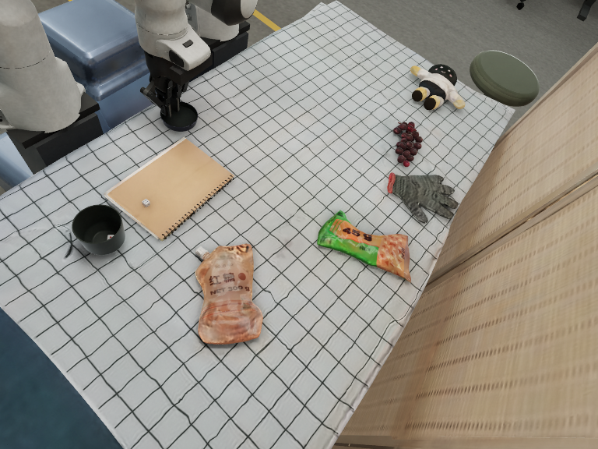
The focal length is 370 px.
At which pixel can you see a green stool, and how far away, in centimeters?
[509, 86], 146.3 centimeters

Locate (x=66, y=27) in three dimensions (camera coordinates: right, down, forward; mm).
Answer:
(-549, -465, 870)

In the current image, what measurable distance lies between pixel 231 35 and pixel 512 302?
3.066 feet

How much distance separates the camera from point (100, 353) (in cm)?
58.0

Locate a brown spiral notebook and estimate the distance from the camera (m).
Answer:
(181, 186), 0.749 m

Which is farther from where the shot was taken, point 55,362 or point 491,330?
point 491,330

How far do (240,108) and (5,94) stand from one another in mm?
458

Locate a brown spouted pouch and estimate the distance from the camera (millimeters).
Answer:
[218,269], 668 millimeters

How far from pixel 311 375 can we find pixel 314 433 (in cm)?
8.7

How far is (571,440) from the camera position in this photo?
1.349 feet

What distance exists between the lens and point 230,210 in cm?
75.7

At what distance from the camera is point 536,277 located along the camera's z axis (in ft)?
2.110

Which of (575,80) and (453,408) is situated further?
(575,80)

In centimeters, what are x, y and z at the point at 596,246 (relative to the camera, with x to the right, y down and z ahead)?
(43.9, 3.3, 54.3)

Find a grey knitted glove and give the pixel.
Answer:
[421,186]

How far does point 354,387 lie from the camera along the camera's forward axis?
63.7cm

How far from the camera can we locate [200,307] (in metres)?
0.648

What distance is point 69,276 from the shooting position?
24.64 inches

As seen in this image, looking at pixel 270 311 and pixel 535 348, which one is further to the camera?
pixel 270 311

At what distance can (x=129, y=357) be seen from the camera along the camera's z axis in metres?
0.586

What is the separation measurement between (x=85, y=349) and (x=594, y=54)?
4.064 ft

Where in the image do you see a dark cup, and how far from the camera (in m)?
(100, 217), 0.657 m
